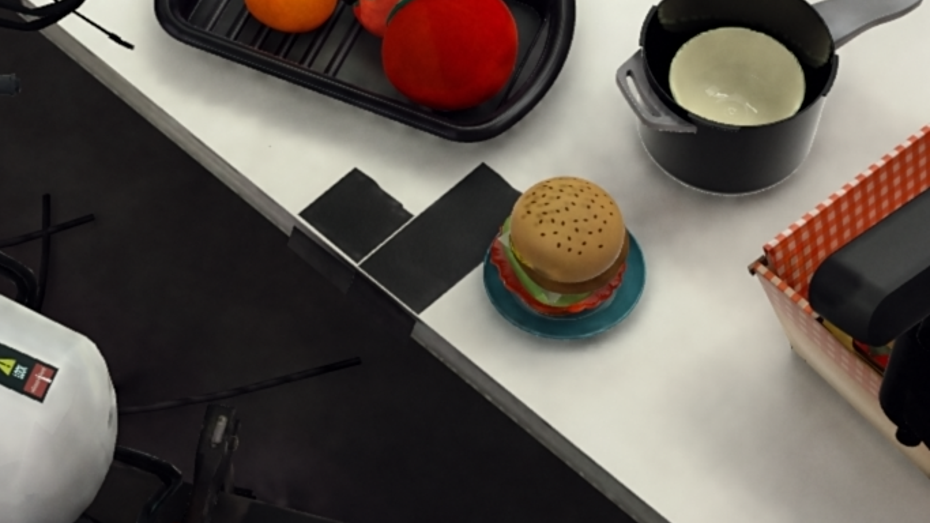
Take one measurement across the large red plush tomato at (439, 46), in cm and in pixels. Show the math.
Actual size: about 8.1 cm
Edges: (382, 46), (517, 46)
Size in pixels = 517 - 382 = 135 px
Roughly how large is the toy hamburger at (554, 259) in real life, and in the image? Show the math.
Actual size: about 7.8 cm
Edges: (522, 299), (608, 194)
Size in pixels = sqrt((608 - 522)^2 + (299 - 194)^2) = 136 px
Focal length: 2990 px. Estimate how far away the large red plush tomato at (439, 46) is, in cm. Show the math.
Depth = focal length * actual size / size in pixels = 2990 * 8.1 / 135 = 179.4 cm
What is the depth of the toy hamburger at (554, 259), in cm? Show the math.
Depth = focal length * actual size / size in pixels = 2990 * 7.8 / 136 = 171.5 cm
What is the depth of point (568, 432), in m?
1.70
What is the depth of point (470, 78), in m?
1.77
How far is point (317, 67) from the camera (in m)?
1.84
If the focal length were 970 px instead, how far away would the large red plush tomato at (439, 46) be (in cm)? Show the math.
Depth = focal length * actual size / size in pixels = 970 * 8.1 / 135 = 58.2 cm
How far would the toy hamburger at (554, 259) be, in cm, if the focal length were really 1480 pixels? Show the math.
Depth = focal length * actual size / size in pixels = 1480 * 7.8 / 136 = 84.9 cm
